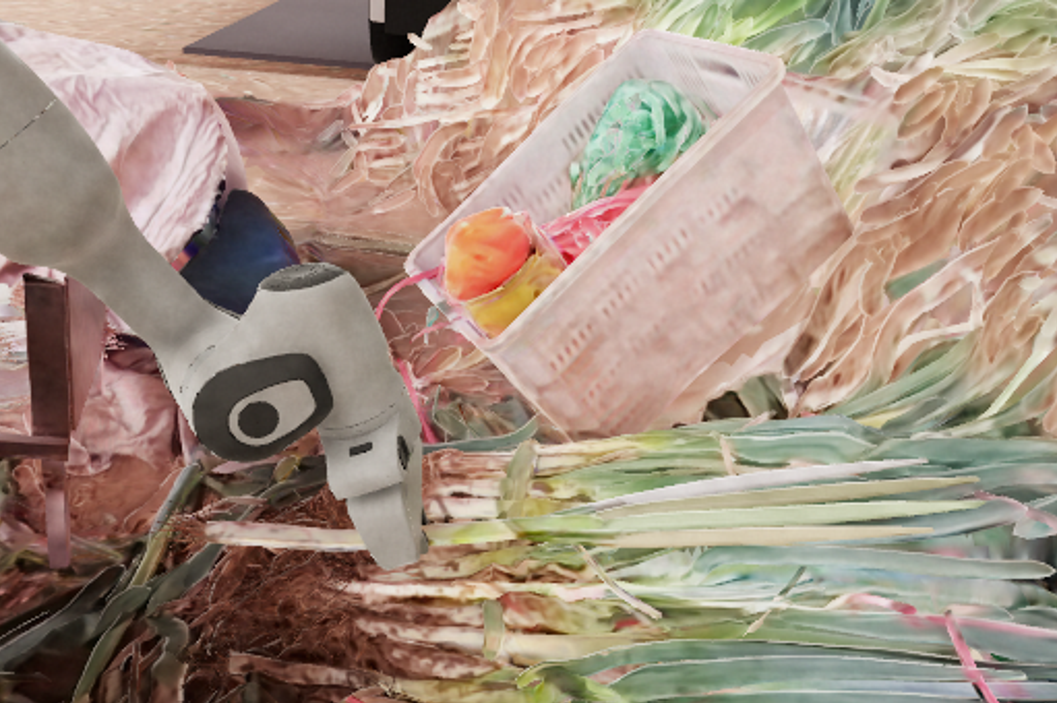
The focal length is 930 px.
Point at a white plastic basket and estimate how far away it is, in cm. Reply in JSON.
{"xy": [602, 309], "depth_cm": 120.5}
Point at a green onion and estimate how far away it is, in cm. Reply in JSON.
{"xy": [658, 520], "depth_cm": 93.2}
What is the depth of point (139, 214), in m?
1.434
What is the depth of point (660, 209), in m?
1.176
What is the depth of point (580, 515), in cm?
93.5
